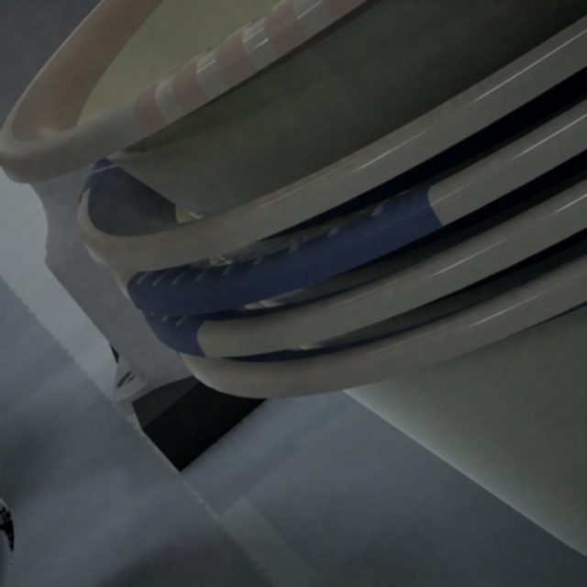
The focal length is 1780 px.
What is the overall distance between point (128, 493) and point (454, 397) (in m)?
0.446

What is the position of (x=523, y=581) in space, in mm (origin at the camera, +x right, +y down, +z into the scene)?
(68, 85, 526)

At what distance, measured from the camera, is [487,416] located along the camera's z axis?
1.314 ft

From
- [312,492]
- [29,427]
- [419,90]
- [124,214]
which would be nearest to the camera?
[419,90]

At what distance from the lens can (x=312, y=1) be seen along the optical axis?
306 mm

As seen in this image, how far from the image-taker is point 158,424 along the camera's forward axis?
79.3 cm

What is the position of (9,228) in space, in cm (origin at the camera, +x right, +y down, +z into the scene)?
(-26.2, -6.0, 164.2)

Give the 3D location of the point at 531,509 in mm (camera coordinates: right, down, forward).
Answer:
(60, 54, 449)

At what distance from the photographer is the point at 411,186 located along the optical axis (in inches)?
13.97

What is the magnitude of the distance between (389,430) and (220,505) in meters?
0.093

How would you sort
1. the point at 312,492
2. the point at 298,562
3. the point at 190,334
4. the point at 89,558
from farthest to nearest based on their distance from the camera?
the point at 89,558 → the point at 312,492 → the point at 298,562 → the point at 190,334

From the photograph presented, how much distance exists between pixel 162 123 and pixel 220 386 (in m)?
0.103

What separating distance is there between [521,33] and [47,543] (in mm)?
571

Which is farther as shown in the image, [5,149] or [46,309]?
[46,309]

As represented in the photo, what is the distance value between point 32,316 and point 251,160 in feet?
3.016

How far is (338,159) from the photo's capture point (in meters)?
0.358

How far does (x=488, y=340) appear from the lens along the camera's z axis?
0.341 m

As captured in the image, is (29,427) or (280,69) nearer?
(280,69)

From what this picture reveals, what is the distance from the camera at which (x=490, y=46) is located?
0.326m

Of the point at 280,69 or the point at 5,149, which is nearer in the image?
the point at 280,69

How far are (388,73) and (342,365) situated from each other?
0.218 feet

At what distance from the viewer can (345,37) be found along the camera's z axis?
330mm

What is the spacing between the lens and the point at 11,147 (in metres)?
0.420
